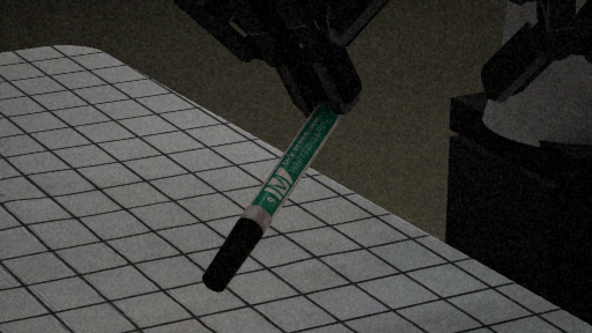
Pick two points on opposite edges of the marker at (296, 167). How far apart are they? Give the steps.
Actual span ≈ 1.6 cm
Edge pixels: (281, 157), (305, 173)
Apparent span = √((305 − 281)² + (173 − 157)²) = 29 px
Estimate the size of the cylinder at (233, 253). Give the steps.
Actual span ≈ 4.6 cm
Edge pixels: (210, 290), (254, 220)
Apparent span = √((254 − 210)² + (290 − 220)²) = 83 px
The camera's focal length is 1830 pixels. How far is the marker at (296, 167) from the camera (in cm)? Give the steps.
Distance = focal length × actual span ÷ apparent span = 1830 × 1.6 ÷ 29 = 101.0 cm
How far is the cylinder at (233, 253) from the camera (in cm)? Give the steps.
Distance = focal length × actual span ÷ apparent span = 1830 × 4.6 ÷ 83 = 101.4 cm
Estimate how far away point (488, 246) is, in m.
1.478
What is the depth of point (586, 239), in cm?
142.2
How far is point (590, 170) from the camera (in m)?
1.381
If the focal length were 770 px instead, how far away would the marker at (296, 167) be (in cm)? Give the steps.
Distance = focal length × actual span ÷ apparent span = 770 × 1.6 ÷ 29 = 42.5 cm
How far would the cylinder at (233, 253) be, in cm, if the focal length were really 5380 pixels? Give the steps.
Distance = focal length × actual span ÷ apparent span = 5380 × 4.6 ÷ 83 = 298.2 cm
